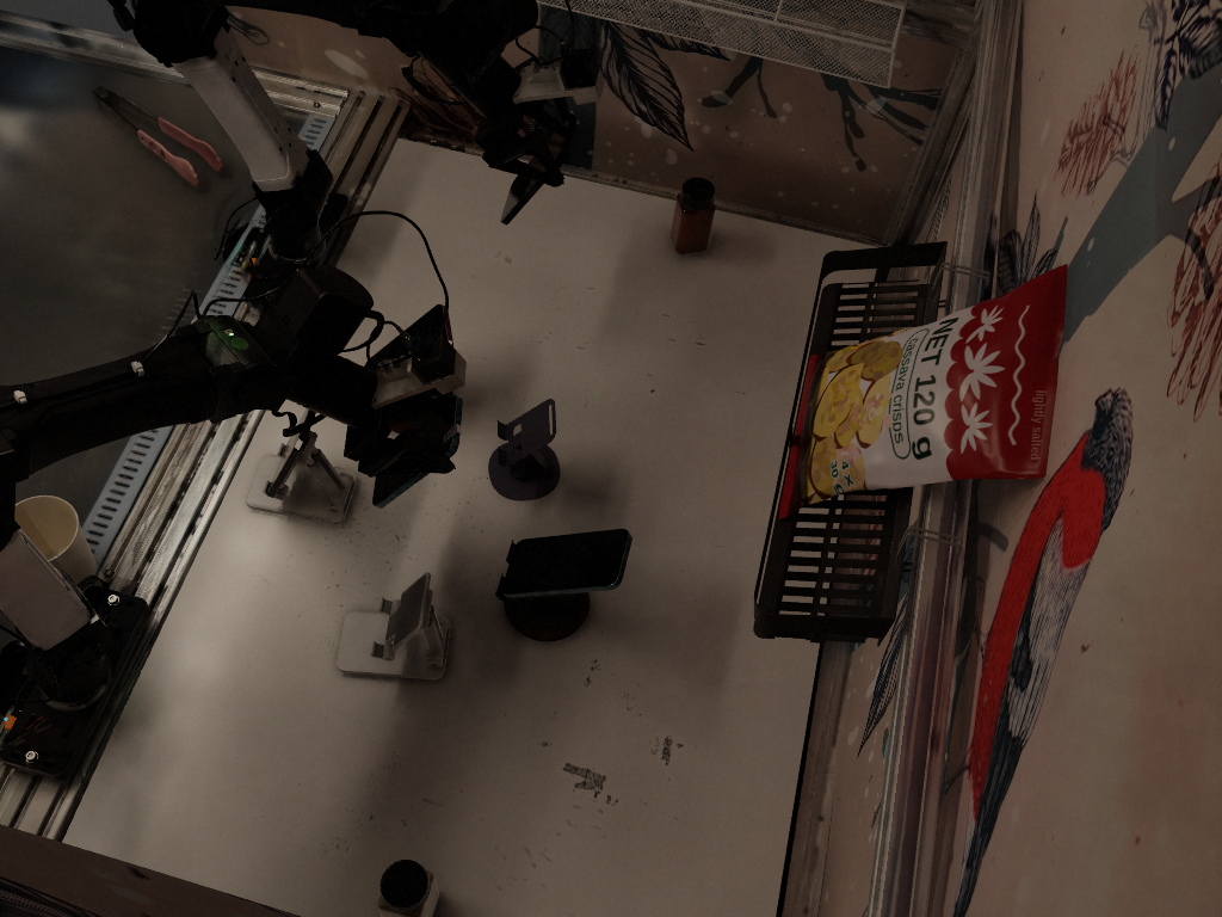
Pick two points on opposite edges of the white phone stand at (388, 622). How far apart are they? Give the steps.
Physical span ~ 11.5 cm
Edge pixels: (345, 619), (450, 627)
Span in pixels = sqrt((450 - 345)**2 + (627 - 619)**2) = 105 px
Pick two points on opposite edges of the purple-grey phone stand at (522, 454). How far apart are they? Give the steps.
Physical span ~ 10.2 cm
Edge pixels: (520, 415), (526, 500)
Span in pixels = sqrt((526 - 520)**2 + (500 - 415)**2) = 85 px
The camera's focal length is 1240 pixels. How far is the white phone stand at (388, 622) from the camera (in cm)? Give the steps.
Depth = focal length * physical span / span in pixels = 1240 * 11.5 / 105 = 135.8 cm
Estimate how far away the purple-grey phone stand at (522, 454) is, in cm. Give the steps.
Depth = focal length * physical span / span in pixels = 1240 * 10.2 / 85 = 148.8 cm
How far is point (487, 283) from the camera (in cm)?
161.9
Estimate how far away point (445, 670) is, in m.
1.336
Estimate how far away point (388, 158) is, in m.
1.736
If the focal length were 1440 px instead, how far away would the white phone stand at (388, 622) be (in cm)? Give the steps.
Depth = focal length * physical span / span in pixels = 1440 * 11.5 / 105 = 157.7 cm
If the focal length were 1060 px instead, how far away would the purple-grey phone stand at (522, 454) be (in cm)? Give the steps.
Depth = focal length * physical span / span in pixels = 1060 * 10.2 / 85 = 127.2 cm
